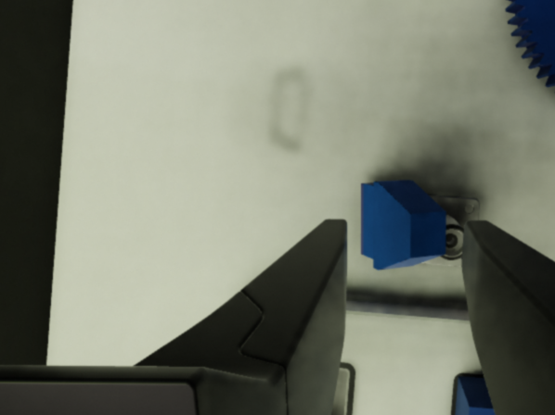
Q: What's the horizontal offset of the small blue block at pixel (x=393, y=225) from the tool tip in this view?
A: 0.1 centimeters left, more or less.
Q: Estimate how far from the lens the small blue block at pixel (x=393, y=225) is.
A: Estimated at 13.3 centimeters.
